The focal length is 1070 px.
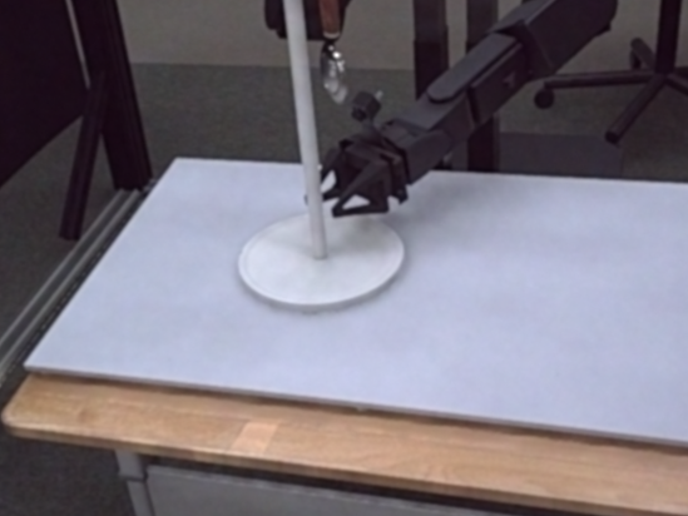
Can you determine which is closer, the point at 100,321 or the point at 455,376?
the point at 455,376

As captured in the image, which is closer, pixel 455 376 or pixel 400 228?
pixel 455 376

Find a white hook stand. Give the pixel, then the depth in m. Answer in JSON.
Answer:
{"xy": [307, 244], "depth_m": 1.374}

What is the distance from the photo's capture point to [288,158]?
2.88 m

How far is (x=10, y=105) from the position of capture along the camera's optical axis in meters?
2.87

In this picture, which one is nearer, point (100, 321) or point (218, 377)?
point (218, 377)

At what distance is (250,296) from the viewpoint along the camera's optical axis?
1307mm

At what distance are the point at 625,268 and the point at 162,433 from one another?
1.914 feet

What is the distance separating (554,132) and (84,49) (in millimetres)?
1239

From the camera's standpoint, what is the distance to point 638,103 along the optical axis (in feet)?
8.96

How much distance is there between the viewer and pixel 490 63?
1403mm

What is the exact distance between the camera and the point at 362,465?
1.08 m

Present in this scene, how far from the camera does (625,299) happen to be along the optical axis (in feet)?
4.07

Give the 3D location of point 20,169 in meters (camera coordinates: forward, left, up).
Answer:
(2.950, 0.900, 0.246)

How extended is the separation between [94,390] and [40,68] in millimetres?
1980

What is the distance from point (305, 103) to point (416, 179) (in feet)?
0.67

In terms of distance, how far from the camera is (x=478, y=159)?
202.2cm

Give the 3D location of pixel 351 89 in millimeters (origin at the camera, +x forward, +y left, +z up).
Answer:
(3207, -22, 504)
